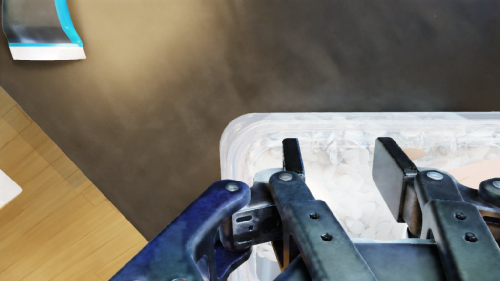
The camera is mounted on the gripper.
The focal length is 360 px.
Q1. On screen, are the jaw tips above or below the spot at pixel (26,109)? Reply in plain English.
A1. In the picture, the jaw tips are below the spot at pixel (26,109).

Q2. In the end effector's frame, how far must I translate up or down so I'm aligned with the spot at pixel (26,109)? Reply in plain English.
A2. For the arm to point straight at the spot at pixel (26,109), its up/down shift in the gripper's frame is 1.0 cm down.

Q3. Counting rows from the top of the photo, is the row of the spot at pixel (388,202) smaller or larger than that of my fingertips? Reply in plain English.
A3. The row number is larger for the spot at pixel (388,202).

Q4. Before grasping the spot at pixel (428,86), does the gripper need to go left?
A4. No.

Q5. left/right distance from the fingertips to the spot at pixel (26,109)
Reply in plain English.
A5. The lateral offset of the spot at pixel (26,109) from the gripper fingertips is 21.2 cm to the left.

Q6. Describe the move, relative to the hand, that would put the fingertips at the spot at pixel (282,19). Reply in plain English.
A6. The displacement from the fingertips to the spot at pixel (282,19) in the end-effector frame is 2.4 cm to the left, 5.4 cm up and 9.3 cm forward.

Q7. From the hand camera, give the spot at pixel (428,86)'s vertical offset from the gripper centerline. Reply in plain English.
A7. The gripper's vertical error to the spot at pixel (428,86), expressed in its own frame, is 1.2 cm up.

